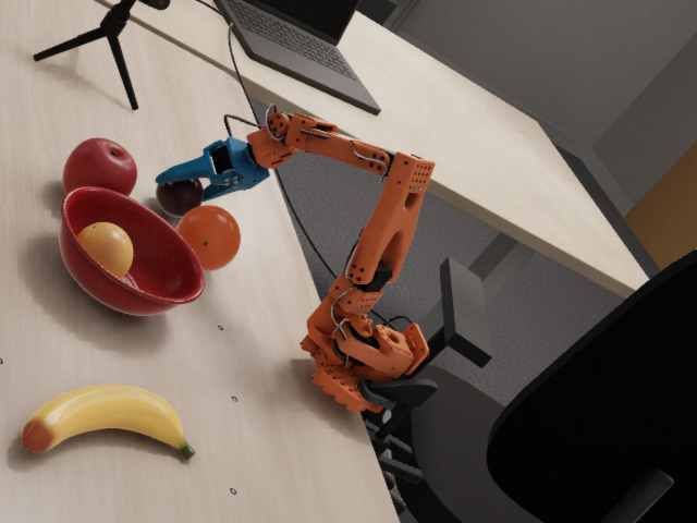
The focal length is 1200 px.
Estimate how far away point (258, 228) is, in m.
1.525
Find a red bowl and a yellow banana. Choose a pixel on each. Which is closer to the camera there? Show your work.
Red bowl: pixel (163, 289), depth ≈ 123.4 cm
Yellow banana: pixel (64, 420), depth ≈ 95.0 cm
Compare the depths: 95.0 < 123.4
Closer to the camera: yellow banana
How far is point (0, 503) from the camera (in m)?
0.884
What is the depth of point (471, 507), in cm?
188.4
